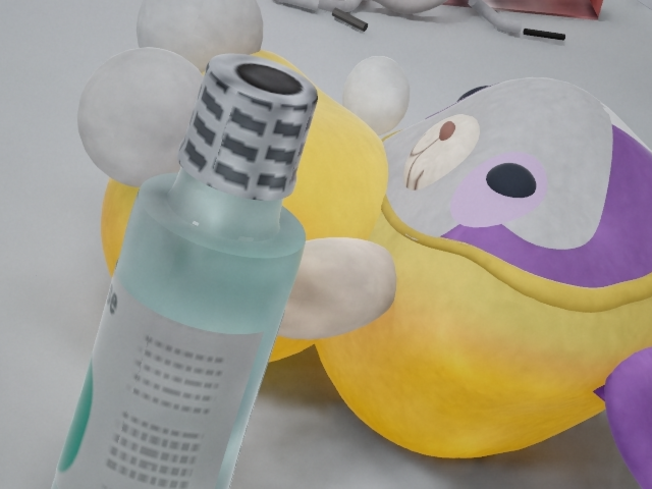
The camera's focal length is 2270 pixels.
Q1. Please report the distance between the lens and the spot at pixel (165,300).
A1. 20.1 inches

Q2. The spot at pixel (311,158) closer than 20 inches to the lens?
A2. No

Q3. What is the distance between the camera and the spot at pixel (204,432)?
A3. 20.6 inches

Q4. Could you tell me how far apart the spot at pixel (165,300) and the spot at pixel (423,486) really are?
A4. 5.4 inches

